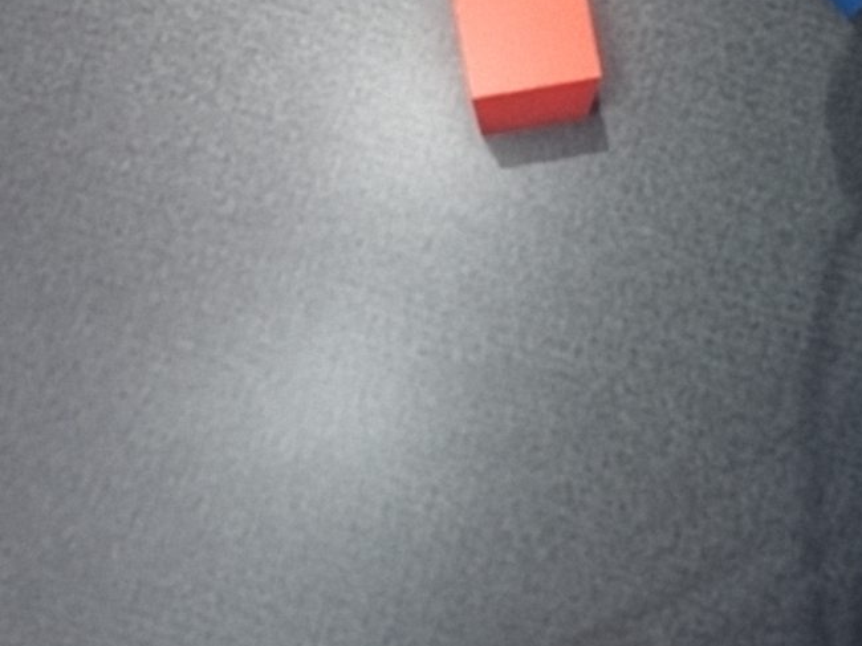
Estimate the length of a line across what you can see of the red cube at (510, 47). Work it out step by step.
True span ≈ 3.0 cm
Edges: (463, 56), (592, 33)
Span in pixels = √((592 − 463)² + (56 − 33)²) = 131 px
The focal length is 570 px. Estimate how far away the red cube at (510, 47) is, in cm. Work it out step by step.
Depth = focal length × true span / span in pixels = 570 × 3.0 / 131 = 13.1 cm
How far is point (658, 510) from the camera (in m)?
0.145
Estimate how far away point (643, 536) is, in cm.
14.5
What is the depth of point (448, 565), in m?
0.145
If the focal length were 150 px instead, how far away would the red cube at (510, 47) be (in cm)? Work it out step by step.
Depth = focal length × true span / span in pixels = 150 × 3.0 / 131 = 3.4 cm
